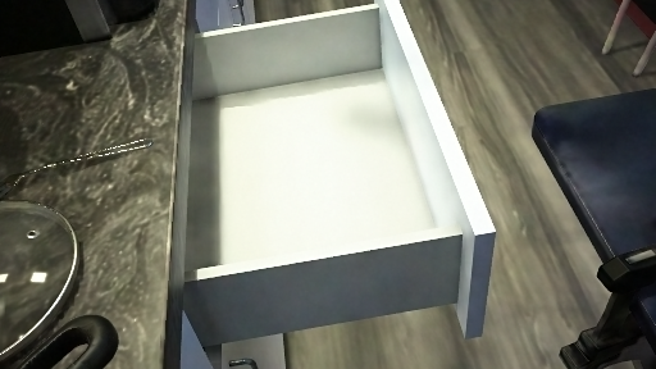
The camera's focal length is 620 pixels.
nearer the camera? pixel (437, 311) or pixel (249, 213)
pixel (249, 213)
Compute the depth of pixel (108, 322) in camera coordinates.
0.259m
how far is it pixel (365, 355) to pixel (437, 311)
0.196m
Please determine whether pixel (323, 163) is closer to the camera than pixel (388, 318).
yes
